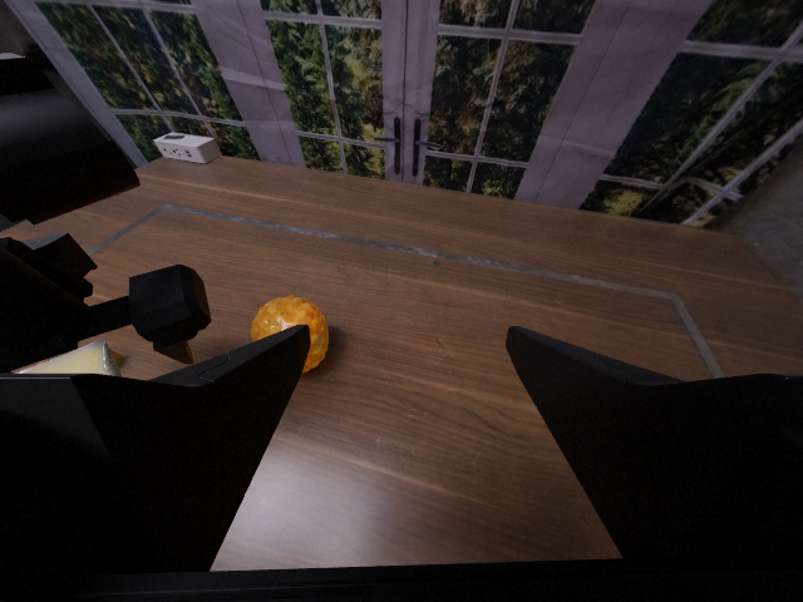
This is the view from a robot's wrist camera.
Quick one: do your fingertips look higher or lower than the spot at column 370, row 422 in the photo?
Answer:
higher
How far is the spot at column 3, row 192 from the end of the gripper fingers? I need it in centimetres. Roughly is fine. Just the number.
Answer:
21
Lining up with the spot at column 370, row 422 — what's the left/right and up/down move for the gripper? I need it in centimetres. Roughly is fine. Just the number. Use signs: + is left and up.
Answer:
[4, -18]
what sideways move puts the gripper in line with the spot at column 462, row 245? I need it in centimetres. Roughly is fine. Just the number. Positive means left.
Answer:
-13
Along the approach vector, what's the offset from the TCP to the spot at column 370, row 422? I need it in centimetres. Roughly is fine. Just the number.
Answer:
13
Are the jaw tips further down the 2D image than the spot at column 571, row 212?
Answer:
yes
